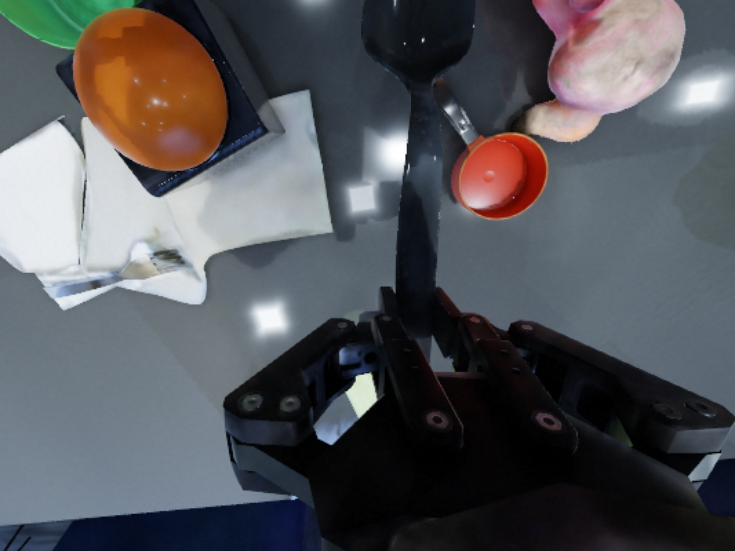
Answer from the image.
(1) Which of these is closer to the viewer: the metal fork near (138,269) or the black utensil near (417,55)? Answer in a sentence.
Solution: Of the black utensil near (417,55) and the metal fork near (138,269), the one nearer the lens is the black utensil.
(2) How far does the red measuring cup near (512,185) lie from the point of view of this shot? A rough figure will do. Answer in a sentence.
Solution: The camera depth at the red measuring cup near (512,185) is 12 in.
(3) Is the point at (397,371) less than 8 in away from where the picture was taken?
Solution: yes
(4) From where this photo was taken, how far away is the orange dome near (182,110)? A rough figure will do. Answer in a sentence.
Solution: The estimated depth of the orange dome near (182,110) from the camera is 7 in.
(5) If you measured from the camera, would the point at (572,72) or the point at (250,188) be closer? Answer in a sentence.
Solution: The point at (572,72) and the point at (250,188) differ in depth, and the closer of them is the point at (572,72).
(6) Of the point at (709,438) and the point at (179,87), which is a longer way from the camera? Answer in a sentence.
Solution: In terms of distance to the camera, between the point at (709,438) and the point at (179,87) the larger belongs to the point at (179,87).
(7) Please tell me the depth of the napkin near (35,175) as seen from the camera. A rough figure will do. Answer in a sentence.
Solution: Seen from the camera, the napkin near (35,175) lies at a depth of 11 in.
